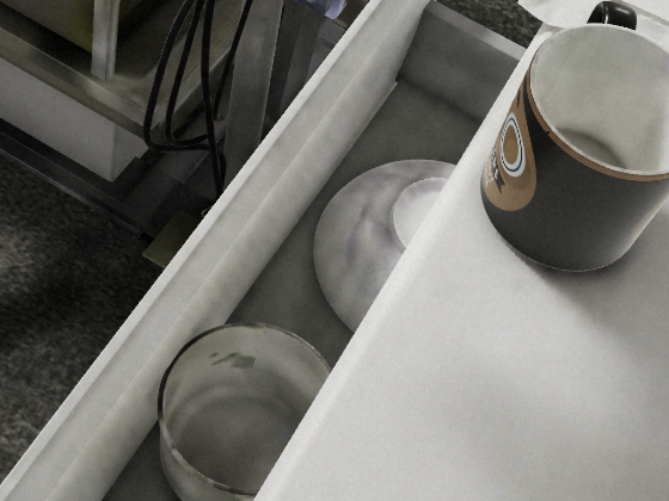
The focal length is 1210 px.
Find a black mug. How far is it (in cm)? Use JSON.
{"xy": [557, 175], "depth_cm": 55.6}
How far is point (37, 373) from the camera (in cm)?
145.9
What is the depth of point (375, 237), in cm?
79.0
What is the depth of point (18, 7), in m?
1.359
